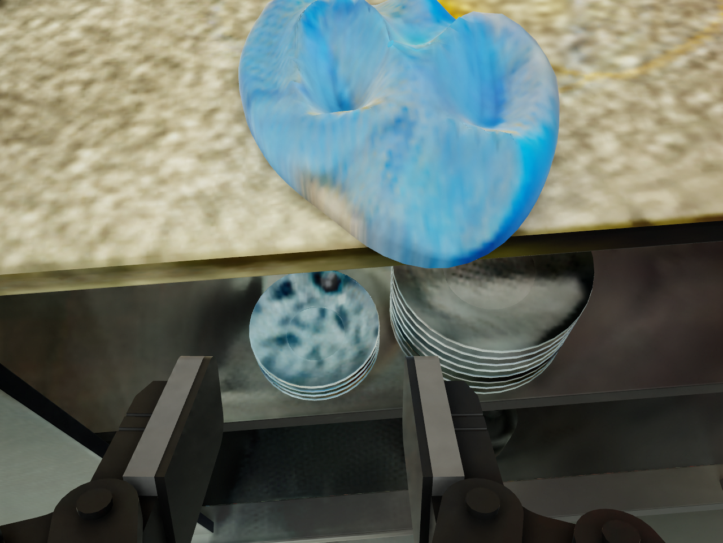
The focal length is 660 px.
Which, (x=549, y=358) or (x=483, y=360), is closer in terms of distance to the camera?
(x=483, y=360)

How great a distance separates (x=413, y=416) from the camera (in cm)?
12.0

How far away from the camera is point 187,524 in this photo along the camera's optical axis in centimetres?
11.8

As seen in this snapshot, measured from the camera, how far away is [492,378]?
585 mm

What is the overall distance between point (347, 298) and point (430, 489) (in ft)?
1.723

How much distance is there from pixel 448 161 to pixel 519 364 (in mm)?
387

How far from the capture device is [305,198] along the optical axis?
233 mm

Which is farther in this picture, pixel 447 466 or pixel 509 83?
pixel 509 83

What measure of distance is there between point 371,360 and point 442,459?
1.658ft

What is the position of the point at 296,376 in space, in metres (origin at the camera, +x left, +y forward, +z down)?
(0.057, 0.588, 0.093)

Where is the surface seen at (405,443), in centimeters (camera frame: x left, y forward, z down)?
(-0.9, 13.9, 3.6)

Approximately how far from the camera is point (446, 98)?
214 millimetres

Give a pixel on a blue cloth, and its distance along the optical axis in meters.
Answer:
(434, 181), 0.207 meters

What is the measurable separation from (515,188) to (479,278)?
0.367 meters

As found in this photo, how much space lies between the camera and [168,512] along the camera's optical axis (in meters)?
0.108

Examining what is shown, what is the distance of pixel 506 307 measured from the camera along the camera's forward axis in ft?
1.837

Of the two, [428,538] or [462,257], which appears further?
[462,257]

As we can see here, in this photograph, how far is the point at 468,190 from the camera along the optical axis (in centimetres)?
21.2
